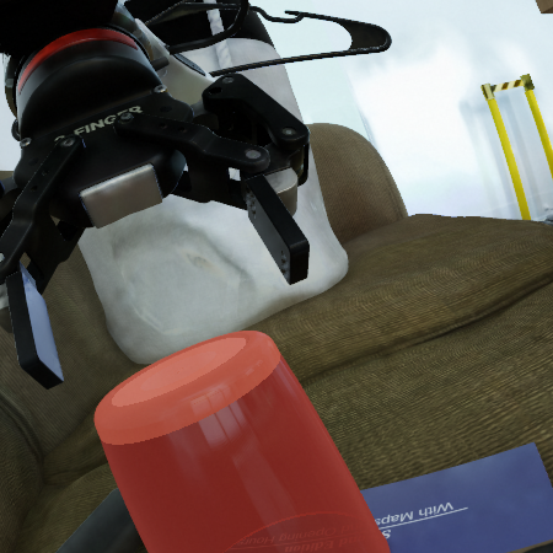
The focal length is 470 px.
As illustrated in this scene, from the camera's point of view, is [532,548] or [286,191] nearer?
[532,548]

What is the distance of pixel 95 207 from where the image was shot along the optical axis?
6.80 inches

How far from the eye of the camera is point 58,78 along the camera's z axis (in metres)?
0.17

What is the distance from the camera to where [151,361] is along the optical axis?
58.5 centimetres

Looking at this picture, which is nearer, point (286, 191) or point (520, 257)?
point (286, 191)

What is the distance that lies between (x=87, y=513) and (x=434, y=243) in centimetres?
51.1

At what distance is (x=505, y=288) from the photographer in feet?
1.25

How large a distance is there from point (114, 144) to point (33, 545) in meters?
0.25

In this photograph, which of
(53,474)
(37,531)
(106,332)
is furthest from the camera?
(106,332)

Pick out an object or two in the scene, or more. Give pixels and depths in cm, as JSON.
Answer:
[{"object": "red cup", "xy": [198, 413], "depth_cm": 10.2}, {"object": "black clothes hanger", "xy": [364, 43], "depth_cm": 45.5}]

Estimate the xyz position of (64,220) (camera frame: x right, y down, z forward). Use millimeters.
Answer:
(-88, -25, 182)

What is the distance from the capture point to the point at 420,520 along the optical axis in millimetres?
142

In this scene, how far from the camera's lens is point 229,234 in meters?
0.50

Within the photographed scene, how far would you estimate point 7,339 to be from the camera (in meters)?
0.40

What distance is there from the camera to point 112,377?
52.0cm

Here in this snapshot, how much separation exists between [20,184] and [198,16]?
443mm

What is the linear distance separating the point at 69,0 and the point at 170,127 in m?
0.10

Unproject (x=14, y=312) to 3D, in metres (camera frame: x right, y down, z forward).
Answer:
(-0.085, 0.010, 0.137)
